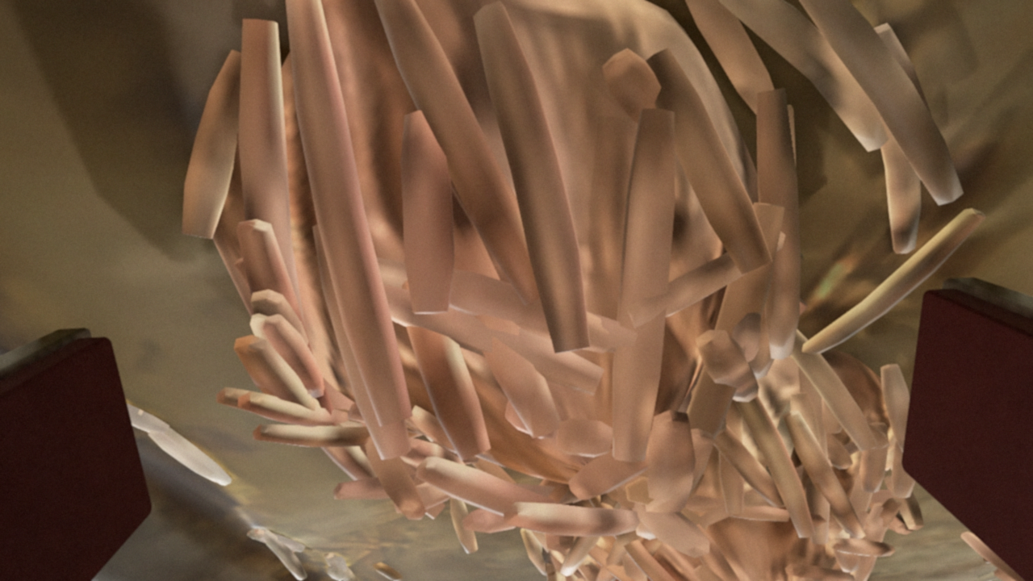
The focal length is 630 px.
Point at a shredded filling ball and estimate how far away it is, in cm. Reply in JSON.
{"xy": [581, 190], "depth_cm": 5.1}
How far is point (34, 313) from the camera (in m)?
0.091
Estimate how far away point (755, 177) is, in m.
0.065
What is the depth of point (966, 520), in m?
0.067
